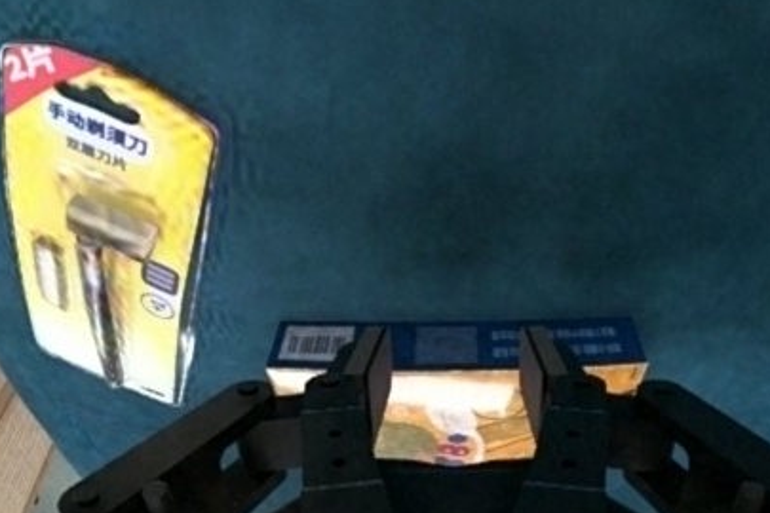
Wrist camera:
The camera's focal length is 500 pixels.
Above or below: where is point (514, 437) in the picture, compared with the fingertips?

In the picture, point (514, 437) is below the fingertips.

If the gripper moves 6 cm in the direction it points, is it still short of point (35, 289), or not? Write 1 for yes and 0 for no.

0

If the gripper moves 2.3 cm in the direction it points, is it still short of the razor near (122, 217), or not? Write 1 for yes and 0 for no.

0

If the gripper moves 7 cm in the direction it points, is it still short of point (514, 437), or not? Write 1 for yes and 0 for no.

0

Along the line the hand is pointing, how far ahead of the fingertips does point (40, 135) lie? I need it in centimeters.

0.5 cm in the pointing direction.

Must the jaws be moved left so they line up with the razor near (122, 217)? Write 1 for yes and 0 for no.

1

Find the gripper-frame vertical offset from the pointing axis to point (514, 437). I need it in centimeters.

It's 6.3 cm down.

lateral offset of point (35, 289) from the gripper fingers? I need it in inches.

About 8.4 in left, I think.

